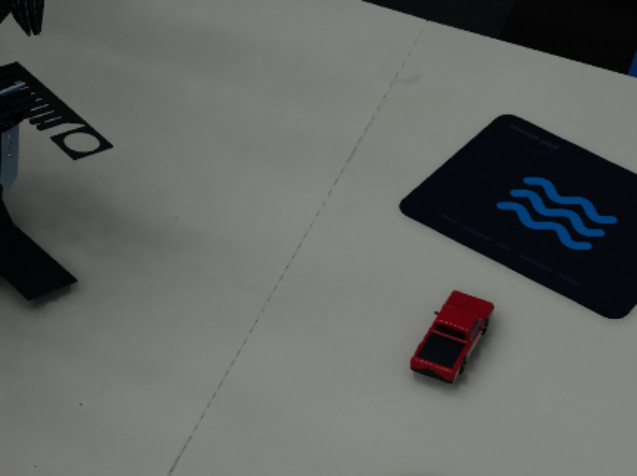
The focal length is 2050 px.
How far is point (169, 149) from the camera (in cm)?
202.7
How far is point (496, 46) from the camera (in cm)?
224.6
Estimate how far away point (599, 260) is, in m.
2.00
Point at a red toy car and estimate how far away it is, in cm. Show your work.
Pixel: (440, 353)
Endpoints: (431, 326), (473, 347)
Size in pixels = √((473 - 431)² + (347 - 326)²) = 47 px
Actual size ≈ 4.3 cm
Depth = focal length · actual size / size in pixels = 2050 · 4.3 / 47 = 187.6 cm
